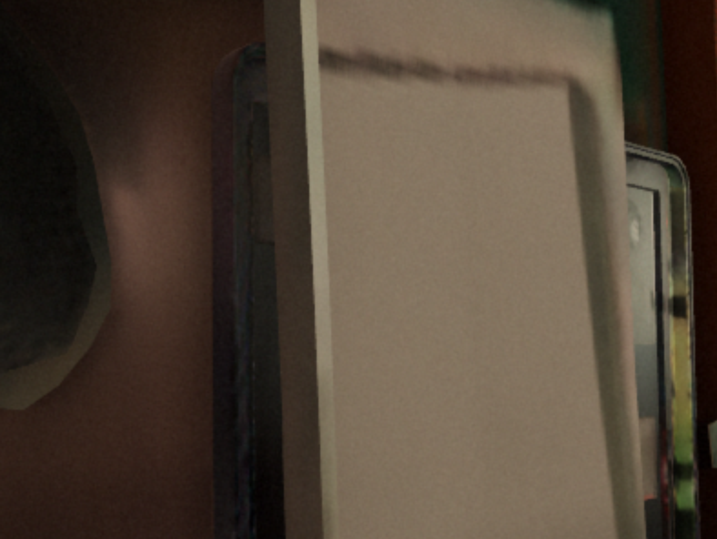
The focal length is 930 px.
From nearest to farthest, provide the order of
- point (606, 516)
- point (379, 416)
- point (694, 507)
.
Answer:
point (379, 416) → point (606, 516) → point (694, 507)

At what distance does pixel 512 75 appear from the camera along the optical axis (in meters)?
0.223

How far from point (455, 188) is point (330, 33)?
0.162ft

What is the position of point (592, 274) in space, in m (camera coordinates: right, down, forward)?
(0.060, 0.001, 0.242)

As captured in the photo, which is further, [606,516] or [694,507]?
[694,507]

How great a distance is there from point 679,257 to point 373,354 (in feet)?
0.461

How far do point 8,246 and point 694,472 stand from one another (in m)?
0.214

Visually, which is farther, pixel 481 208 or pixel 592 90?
pixel 592 90

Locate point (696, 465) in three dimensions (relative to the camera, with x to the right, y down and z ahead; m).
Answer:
(0.098, 0.057, 0.274)

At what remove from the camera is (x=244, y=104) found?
0.173m

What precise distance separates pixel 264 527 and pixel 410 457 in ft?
0.106

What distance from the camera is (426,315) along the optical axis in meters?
0.192

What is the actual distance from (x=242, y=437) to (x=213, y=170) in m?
0.049

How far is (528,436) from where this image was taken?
0.720 ft

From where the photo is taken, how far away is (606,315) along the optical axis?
24.6cm

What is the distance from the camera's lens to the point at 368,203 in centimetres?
17.8

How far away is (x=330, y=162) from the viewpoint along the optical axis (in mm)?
169

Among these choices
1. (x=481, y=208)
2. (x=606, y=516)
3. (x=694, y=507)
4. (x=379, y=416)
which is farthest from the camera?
(x=694, y=507)

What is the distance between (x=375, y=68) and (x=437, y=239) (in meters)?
0.038

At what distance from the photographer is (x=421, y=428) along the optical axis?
0.188 metres

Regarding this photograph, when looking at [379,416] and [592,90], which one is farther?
[592,90]

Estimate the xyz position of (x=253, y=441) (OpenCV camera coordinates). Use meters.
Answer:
(-0.019, 0.032, 0.169)

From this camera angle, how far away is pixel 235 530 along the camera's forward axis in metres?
0.158
